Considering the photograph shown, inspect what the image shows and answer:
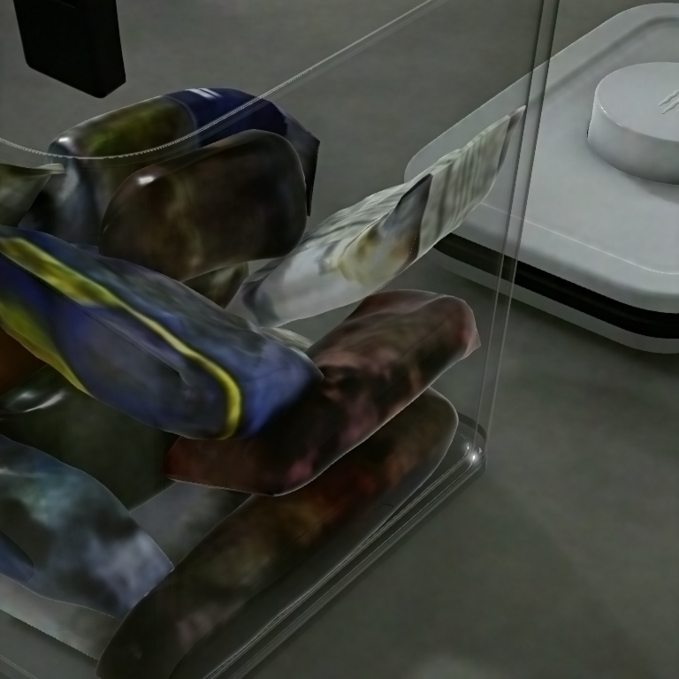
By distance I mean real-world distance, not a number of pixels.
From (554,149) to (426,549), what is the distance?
0.152 metres

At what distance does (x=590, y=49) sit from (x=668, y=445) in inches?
6.40

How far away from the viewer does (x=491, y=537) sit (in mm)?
467

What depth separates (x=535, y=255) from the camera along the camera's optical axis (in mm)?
517

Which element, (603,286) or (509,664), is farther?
(603,286)

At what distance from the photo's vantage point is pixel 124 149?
0.440 metres

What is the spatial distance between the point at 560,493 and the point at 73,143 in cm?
15.0

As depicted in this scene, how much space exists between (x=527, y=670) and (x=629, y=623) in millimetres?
30

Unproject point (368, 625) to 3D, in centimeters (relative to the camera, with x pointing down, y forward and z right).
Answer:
(6.6, 44.1, 0.7)

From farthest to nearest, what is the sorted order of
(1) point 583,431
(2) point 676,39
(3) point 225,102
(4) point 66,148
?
(2) point 676,39 > (1) point 583,431 > (3) point 225,102 > (4) point 66,148

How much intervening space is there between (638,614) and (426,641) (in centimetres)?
5.1

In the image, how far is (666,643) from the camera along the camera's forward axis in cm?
44.0

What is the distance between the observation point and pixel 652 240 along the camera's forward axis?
1.725 ft

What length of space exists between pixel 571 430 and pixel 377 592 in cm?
8.2

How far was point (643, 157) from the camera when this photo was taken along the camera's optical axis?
0.550 m

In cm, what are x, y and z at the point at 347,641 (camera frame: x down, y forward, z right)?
(6.9, 43.7, 0.2)

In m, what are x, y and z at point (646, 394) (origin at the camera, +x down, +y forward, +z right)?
(0.015, 0.517, 0.082)

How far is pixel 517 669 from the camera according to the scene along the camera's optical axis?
1.415 feet

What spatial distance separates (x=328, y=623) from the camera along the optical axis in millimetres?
441

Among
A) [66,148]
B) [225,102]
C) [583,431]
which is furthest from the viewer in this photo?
[583,431]

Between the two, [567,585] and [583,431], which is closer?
[567,585]

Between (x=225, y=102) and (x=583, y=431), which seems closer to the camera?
(x=225, y=102)

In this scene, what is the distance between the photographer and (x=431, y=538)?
0.466 m
